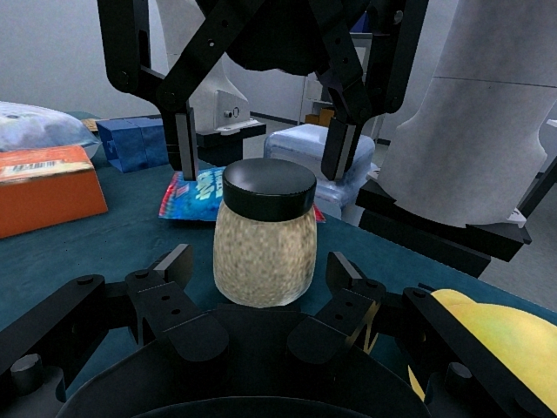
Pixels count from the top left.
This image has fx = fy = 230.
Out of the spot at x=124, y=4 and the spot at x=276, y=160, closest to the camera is the spot at x=124, y=4.
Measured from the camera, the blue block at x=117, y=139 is 31.9 centimetres away.
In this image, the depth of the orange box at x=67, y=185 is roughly 22.3 centimetres.
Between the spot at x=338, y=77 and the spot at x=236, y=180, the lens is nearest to the spot at x=338, y=77.
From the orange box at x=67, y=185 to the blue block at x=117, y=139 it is 12.2 centimetres.
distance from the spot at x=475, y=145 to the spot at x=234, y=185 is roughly 24.6 centimetres
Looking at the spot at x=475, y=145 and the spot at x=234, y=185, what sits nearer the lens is the spot at x=234, y=185.
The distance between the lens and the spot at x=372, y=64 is 13.5 centimetres.
